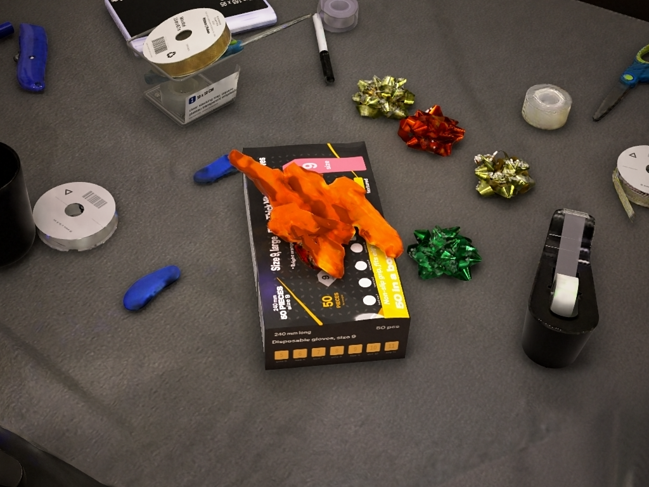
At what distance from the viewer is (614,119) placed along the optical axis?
1137 mm

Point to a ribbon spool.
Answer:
[202,32]

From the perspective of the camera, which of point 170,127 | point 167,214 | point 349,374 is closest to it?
point 349,374

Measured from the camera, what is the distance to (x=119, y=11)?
3.975ft

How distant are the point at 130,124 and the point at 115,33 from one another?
181 millimetres

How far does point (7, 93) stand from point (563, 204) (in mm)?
655

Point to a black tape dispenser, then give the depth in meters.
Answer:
(566,232), 0.918 meters

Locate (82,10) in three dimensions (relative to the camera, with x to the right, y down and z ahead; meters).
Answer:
(-0.318, -0.306, 1.239)

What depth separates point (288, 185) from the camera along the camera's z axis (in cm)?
90.8

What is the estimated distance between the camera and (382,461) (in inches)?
31.66

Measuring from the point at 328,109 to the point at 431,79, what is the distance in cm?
14.5

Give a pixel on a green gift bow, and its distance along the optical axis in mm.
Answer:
[434,252], 944 mm

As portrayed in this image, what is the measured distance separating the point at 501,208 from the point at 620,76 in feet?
1.005

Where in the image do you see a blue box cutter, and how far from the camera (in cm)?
(25, 75), 112.0 cm

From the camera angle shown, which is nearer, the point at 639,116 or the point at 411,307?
the point at 411,307

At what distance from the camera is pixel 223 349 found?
87.5cm

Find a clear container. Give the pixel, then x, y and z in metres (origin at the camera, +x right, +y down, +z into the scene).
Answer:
(220, 87), at (-0.119, -0.178, 1.081)

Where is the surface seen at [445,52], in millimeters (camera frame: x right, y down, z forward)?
(156, -245, 1214)

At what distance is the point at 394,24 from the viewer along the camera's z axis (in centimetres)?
125.2

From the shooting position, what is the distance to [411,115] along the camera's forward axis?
108.7 centimetres

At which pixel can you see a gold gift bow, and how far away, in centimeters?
(508, 176), 102.2 centimeters

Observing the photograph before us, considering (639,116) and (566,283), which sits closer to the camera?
(566,283)

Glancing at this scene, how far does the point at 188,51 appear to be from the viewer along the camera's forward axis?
1.027 m
